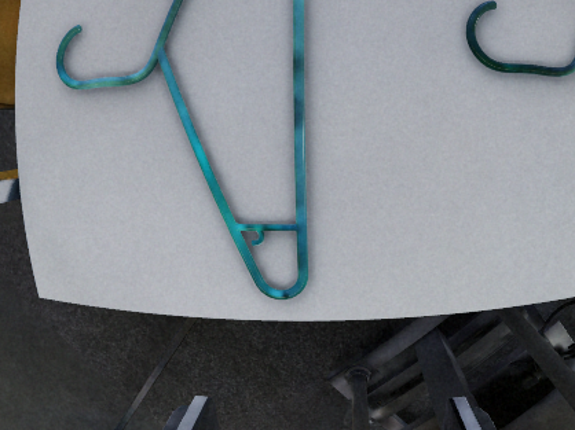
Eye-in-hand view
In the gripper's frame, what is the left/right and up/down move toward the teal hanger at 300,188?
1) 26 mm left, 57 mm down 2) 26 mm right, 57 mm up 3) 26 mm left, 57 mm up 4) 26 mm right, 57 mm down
3
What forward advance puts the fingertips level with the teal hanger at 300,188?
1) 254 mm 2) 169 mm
2
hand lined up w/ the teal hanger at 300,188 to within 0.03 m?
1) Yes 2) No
2
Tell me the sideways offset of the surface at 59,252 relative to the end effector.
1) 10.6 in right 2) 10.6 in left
2
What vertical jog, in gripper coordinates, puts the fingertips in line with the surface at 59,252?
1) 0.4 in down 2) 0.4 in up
1
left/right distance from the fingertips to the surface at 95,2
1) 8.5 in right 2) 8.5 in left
2
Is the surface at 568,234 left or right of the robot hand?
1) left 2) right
2
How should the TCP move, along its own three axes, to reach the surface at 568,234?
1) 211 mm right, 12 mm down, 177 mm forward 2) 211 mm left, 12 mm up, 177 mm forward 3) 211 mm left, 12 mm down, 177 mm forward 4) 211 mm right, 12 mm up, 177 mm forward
4
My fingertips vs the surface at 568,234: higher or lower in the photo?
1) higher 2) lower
2
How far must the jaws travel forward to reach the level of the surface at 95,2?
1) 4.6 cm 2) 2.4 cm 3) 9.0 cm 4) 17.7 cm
4
